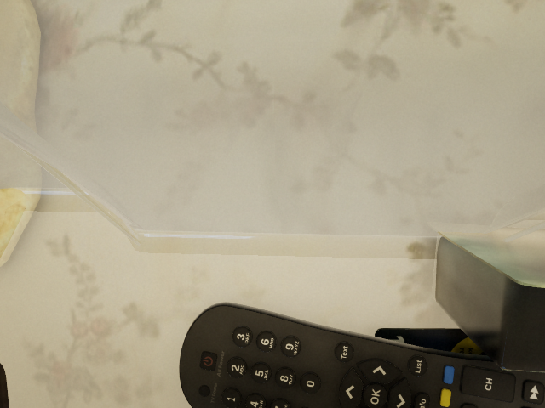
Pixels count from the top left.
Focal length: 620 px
The camera is separated from the spot at pixel [501, 248] by 10 inches.
The z-distance from the camera to the spot at pixel [490, 242] is 10 inches.
The segment joining the spot at pixel [508, 394] and the spot at pixel [501, 248] has a length of 2 inches.
Looking through the camera, the spot at pixel [503, 235] is about 11 inches away.
The spot at pixel [503, 235] and the spot at pixel [367, 378] are 4 inches apart.
The camera is separated from the spot at pixel [243, 361] by 10 inches.
The spot at pixel [383, 369] and the spot at pixel [490, 242] sit about 3 inches from each other.
